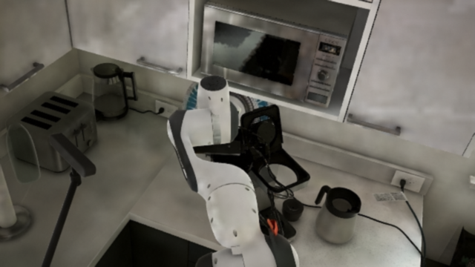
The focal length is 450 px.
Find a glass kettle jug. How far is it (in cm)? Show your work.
Location: (110, 73)
Edge pixels: (110, 63), (117, 115)
Apparent span = √((117 - 110)² + (115 - 63)²) = 52 px
Actual span ≈ 25.8 cm
Distance = focal length × actual span / apparent span = 450 × 25.8 / 52 = 223.3 cm
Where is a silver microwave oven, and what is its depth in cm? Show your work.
Location: (329, 62)
Edge pixels: (312, 65), (337, 72)
Apparent span = √((337 - 312)² + (72 - 65)²) = 26 px
Actual span ≈ 8.3 cm
Distance = focal length × actual span / apparent span = 450 × 8.3 / 26 = 143.7 cm
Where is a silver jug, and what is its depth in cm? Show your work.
Location: (341, 229)
Edge pixels: (328, 240), (342, 187)
Apparent span = √((342 - 328)² + (240 - 187)²) = 55 px
Actual span ≈ 21.4 cm
Distance = focal length × actual span / apparent span = 450 × 21.4 / 55 = 175.1 cm
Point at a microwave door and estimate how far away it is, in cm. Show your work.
Location: (245, 49)
Edge pixels: (202, 38), (312, 65)
Apparent span = √((312 - 202)² + (65 - 38)²) = 113 px
Actual span ≈ 38.8 cm
Distance = focal length × actual span / apparent span = 450 × 38.8 / 113 = 154.5 cm
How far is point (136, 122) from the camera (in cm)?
223.5
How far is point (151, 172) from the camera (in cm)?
196.4
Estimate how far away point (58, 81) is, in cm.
220.6
